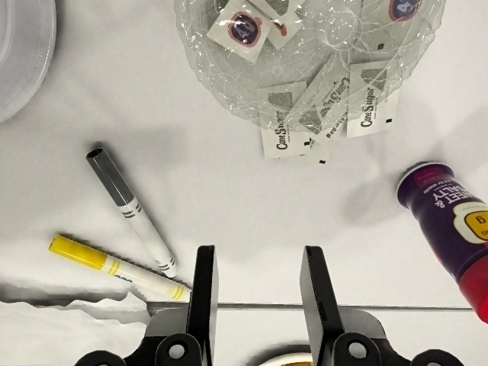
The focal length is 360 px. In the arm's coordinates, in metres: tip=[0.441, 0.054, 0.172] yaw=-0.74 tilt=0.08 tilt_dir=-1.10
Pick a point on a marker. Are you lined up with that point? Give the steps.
Marker: pixel (148, 280)
Where the gripper would land: (237, 111)
Offset right in the image ≈ -0.085 m
Offset up in the image ≈ -0.159 m
Image right, in the arm's axes = (cos(yaw), sin(yaw)) = (cos(-0.74), sin(-0.74)) = (0.738, -0.674)
Image up, in the arm's axes = (-sin(yaw), cos(yaw)) = (0.674, 0.738)
Move = offset right × image right + offset up × image up = -0.085 × (0.738, -0.674) + (-0.159) × (0.674, 0.738) = (-0.170, -0.060) m
Target = tip + move = (0.441, 0.054) + (-0.170, -0.060) = (0.271, -0.006) m
Distance to move = √((-0.170)² + (-0.060)²) = 0.180 m
Lined up (within 0.02 m)? 0.180 ≥ 0.02, so no
